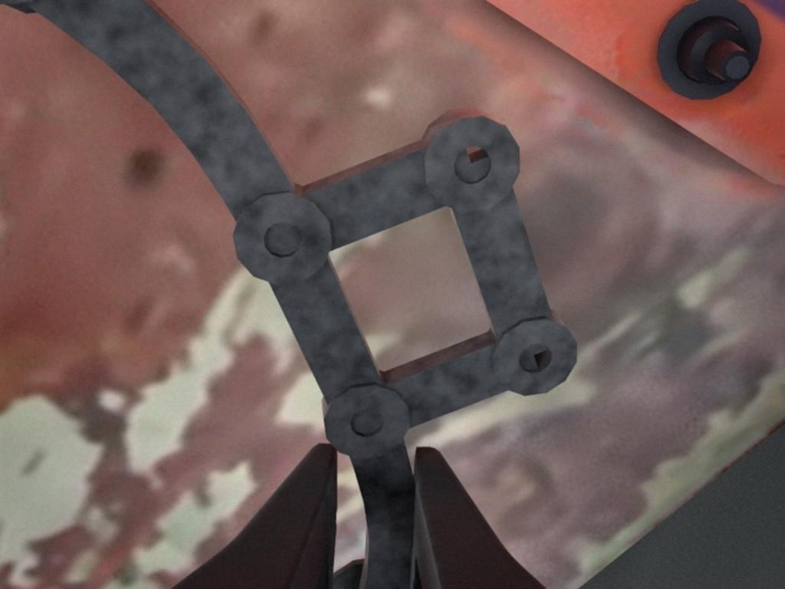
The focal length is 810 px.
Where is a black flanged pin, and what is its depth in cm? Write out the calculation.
Pixel: (686, 63)
Edge pixels: (657, 49), (759, 49)
Size in the image = 759 - 657 = 102 px
Physical size ~ 1.4 cm
Depth = focal length * physical size / size in the image = 810 * 1.4 / 102 = 11.1 cm
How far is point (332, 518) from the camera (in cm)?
10.8
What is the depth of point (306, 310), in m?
0.09
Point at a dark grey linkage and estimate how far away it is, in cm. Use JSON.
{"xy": [169, 77], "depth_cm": 8.0}
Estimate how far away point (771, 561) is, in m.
1.18
